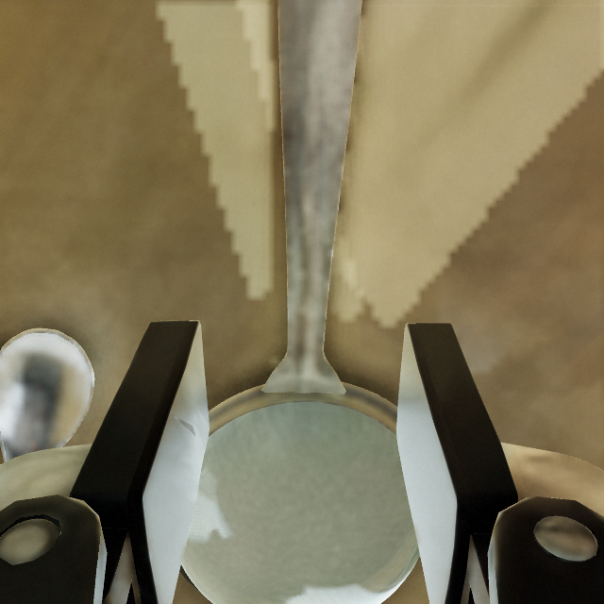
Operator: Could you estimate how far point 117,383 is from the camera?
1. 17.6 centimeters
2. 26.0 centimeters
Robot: 1
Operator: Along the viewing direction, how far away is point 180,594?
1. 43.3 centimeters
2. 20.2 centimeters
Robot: 2
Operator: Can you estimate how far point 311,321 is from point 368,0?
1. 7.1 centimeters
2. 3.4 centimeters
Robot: 1
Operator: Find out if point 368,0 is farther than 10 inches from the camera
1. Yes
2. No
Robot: 2
